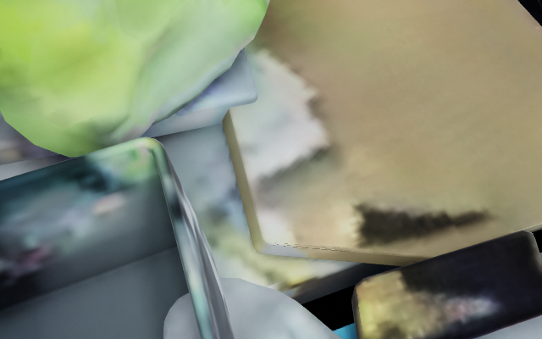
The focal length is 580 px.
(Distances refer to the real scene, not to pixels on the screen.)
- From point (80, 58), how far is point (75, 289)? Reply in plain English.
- Straight line: 80 millimetres.
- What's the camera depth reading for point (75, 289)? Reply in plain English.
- About 205 millimetres from the camera.
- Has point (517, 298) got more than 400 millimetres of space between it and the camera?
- no
